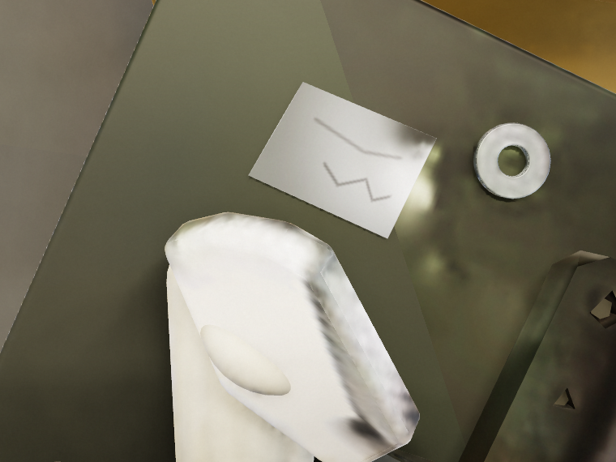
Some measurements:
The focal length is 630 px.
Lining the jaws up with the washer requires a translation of 0.073 metres right and 0.067 metres up.
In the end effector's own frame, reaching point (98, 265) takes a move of 0.031 metres left, 0.038 metres up and 0.034 metres forward.
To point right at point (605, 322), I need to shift 0.100 metres right and 0.027 metres up.
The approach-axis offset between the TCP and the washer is 0.043 metres.
